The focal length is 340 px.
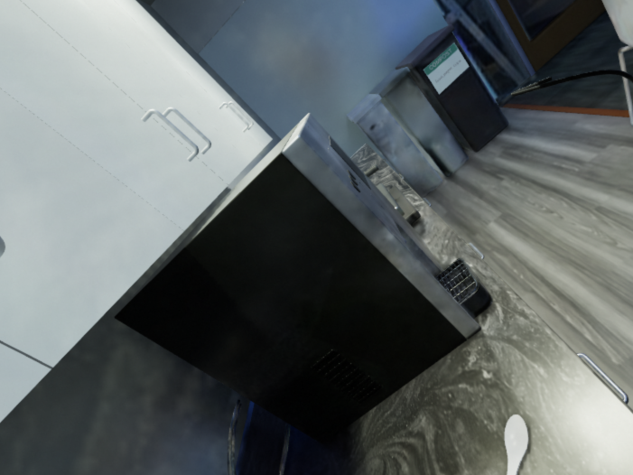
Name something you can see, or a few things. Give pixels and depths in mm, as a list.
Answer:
- white spoon (518, 430): 407 mm

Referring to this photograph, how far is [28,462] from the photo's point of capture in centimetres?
48.9

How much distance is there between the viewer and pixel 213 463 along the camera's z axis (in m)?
0.650

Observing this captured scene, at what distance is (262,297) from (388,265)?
0.201 m

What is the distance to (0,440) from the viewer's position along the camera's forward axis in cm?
48.9

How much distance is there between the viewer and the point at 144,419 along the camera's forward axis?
2.052 ft

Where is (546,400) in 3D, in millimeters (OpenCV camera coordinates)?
(307, 217, 408)

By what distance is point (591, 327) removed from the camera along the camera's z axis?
121.4cm

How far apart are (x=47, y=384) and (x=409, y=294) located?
559mm

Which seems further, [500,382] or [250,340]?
[250,340]

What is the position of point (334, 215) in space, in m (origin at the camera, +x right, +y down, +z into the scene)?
(0.031, -0.031, 0.491)

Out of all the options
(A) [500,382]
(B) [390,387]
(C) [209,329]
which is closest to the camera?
(A) [500,382]

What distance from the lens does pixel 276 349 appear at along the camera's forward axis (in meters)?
0.586

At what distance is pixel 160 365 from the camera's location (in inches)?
28.50

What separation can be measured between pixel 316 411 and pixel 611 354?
1177 millimetres

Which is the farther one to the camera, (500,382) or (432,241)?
(432,241)

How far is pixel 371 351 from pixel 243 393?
0.238m

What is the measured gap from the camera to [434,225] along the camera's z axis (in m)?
0.940
